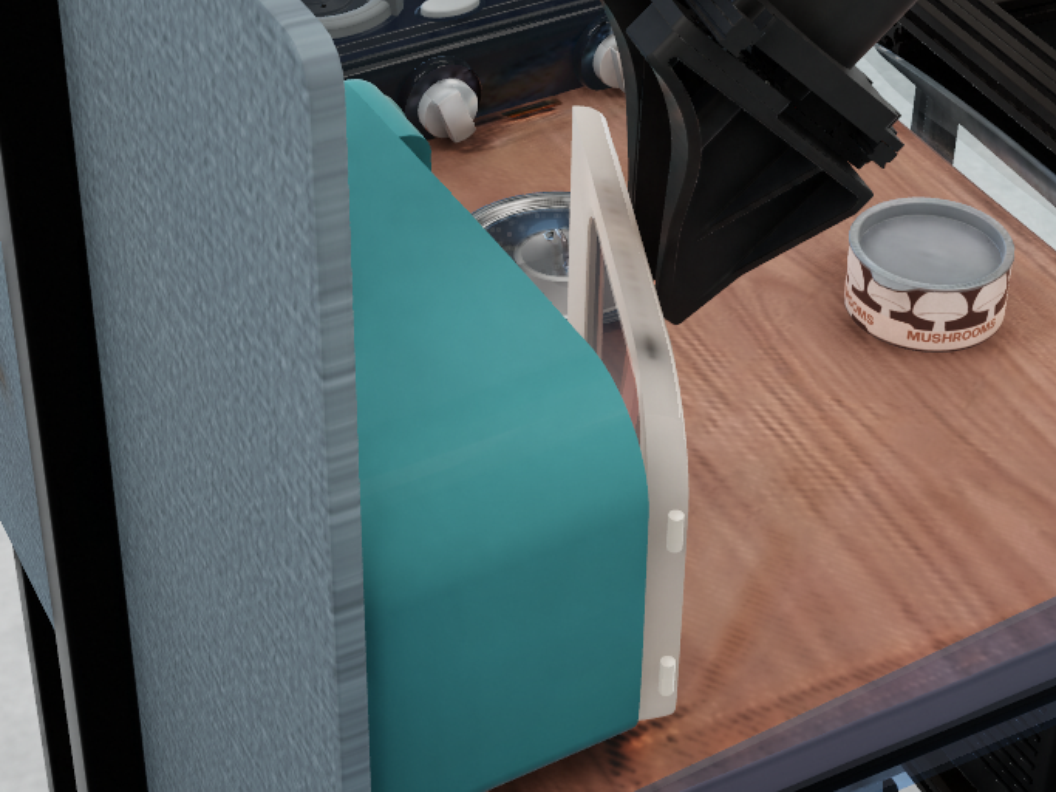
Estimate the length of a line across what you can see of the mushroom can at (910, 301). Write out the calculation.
Actual size: about 6.5 cm
Opposite edges: (844, 292), (1004, 315)
Size in pixels = sqrt((1004 - 844)^2 + (315 - 292)^2) = 162 px
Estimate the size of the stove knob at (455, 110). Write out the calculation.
Actual size: about 2.9 cm
Opposite edges: (417, 110), (477, 110)
Size in pixels = 477 - 417 = 60 px
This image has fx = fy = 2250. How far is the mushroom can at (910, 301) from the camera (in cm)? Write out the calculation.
Depth = focal length * actual size / size in pixels = 2250 * 6.5 / 162 = 90.3 cm
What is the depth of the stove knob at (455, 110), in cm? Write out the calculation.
Depth = focal length * actual size / size in pixels = 2250 * 2.9 / 60 = 108.8 cm
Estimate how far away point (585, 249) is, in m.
0.754
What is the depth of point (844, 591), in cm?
78.4
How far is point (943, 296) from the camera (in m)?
0.885
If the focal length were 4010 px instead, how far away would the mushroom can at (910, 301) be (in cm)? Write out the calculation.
Depth = focal length * actual size / size in pixels = 4010 * 6.5 / 162 = 160.9 cm
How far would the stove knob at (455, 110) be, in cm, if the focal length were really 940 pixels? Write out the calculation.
Depth = focal length * actual size / size in pixels = 940 * 2.9 / 60 = 45.4 cm
